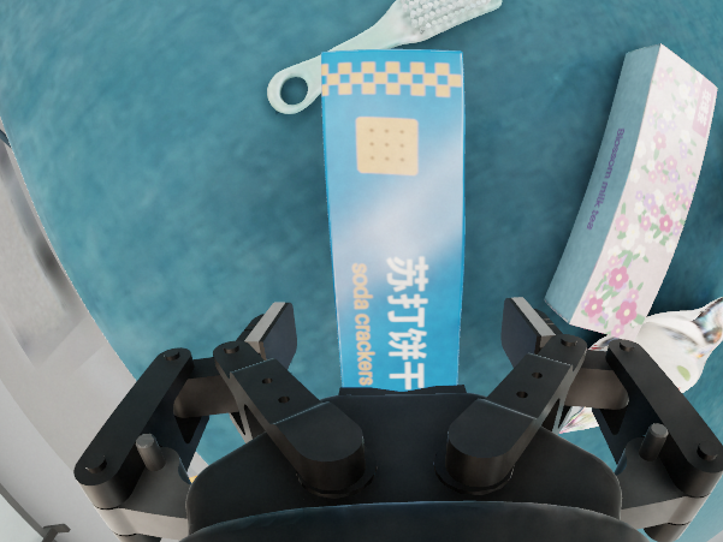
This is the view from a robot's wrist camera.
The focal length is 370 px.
* **the pink floral box at pixel (611, 250) vs the long blue snack box at pixel (418, 239) nearer:** long blue snack box
* **shallower of point (214, 162) and point (383, 183):** point (383, 183)
* **the light green brush at pixel (449, 12) depth (from camera) (centimetres):** 18.5
* **point (282, 146) camera depth (centimetres):** 22.3
* **point (338, 23) camera depth (centimetres):** 19.7
* **estimated depth of point (208, 17) (centimetres):** 19.9
